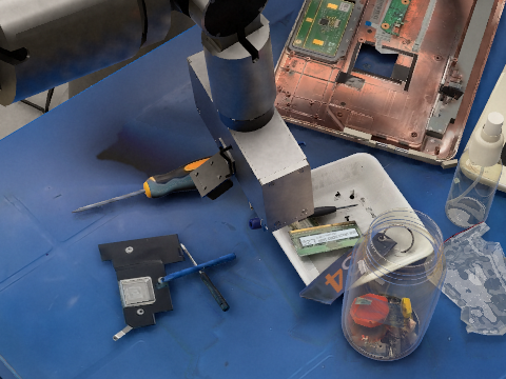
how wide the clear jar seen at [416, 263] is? Roughly 8 cm.
